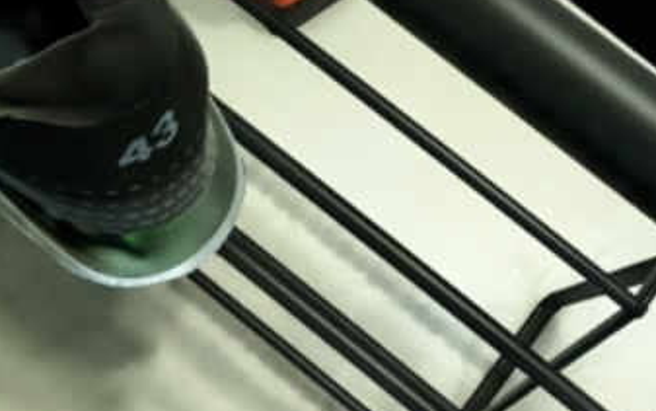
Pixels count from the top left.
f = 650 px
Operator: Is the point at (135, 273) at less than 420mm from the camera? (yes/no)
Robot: Yes.
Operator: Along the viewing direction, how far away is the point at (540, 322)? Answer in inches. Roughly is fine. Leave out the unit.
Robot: 20
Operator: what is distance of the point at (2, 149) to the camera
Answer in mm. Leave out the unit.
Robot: 177
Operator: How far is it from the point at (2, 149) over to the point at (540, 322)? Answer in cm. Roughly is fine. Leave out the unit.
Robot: 43
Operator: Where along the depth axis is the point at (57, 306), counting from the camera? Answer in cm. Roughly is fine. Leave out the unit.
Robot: 47
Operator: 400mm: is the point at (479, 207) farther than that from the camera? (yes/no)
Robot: Yes.
